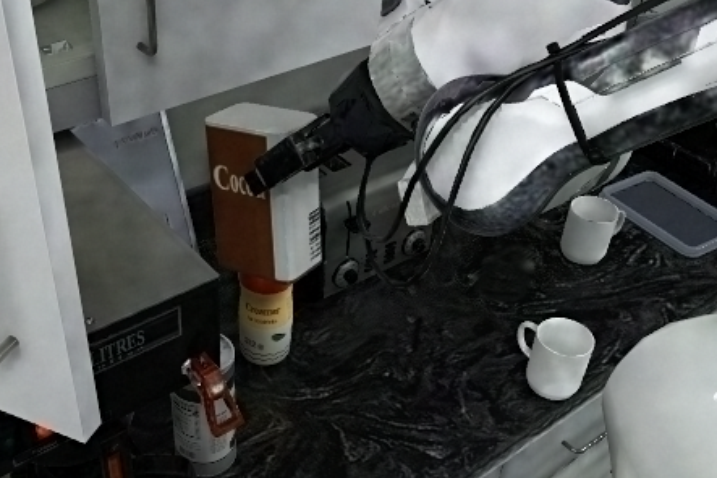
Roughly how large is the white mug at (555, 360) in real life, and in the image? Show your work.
Physical span ≈ 11.4 cm
Opposite edges: (555, 317), (555, 400)
Span in the image = 400 − 317 = 83 px
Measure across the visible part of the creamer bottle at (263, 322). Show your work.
Physical span ≈ 7.1 cm
Opposite edges: (239, 322), (290, 324)
Span in the image = √((290 − 239)² + (324 − 322)²) = 51 px
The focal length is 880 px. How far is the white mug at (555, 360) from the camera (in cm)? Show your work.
Depth = focal length × physical span ÷ span in the image = 880 × 11.4 ÷ 83 = 120.9 cm
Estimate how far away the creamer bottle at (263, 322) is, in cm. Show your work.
Depth = focal length × physical span ÷ span in the image = 880 × 7.1 ÷ 51 = 122.5 cm
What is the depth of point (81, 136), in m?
1.192
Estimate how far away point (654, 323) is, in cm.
135.5
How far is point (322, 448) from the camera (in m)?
1.139
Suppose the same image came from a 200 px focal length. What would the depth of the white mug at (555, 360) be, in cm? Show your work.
Depth = focal length × physical span ÷ span in the image = 200 × 11.4 ÷ 83 = 27.5 cm
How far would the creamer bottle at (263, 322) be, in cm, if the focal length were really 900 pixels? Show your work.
Depth = focal length × physical span ÷ span in the image = 900 × 7.1 ÷ 51 = 125.3 cm
